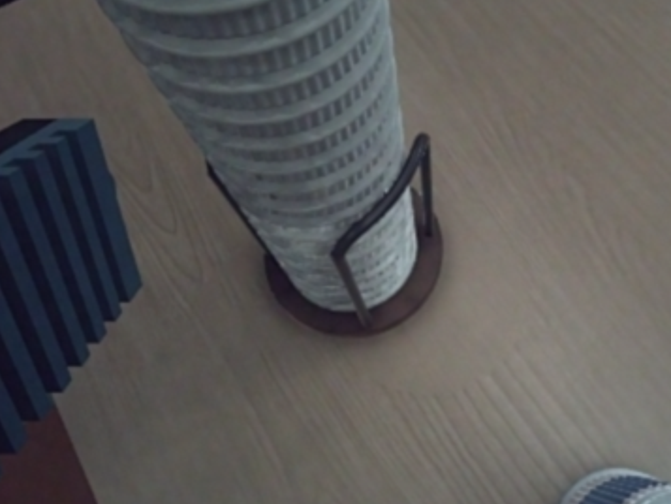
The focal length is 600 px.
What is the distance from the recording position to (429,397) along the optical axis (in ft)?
1.11

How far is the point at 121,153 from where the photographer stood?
1.434ft

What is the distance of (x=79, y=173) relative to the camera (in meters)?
0.07

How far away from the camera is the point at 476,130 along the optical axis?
15.68 inches

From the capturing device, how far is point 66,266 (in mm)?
72

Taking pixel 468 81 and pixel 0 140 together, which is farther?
pixel 468 81

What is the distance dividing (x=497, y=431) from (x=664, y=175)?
0.20 metres

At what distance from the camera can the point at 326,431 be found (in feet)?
1.12

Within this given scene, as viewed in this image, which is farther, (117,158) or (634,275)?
(117,158)

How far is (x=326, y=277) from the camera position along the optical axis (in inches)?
11.78

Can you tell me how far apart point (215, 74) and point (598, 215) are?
0.28 meters

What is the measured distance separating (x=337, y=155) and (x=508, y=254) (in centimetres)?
19.4

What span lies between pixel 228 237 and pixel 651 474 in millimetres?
283

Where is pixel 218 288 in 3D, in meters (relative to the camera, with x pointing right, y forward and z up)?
(-0.069, 0.386, -0.022)

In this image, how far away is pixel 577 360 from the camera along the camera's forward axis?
13.02 inches

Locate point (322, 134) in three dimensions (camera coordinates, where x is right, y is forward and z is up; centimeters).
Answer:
(-0.4, 18.9, 3.7)

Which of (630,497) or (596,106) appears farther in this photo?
(596,106)
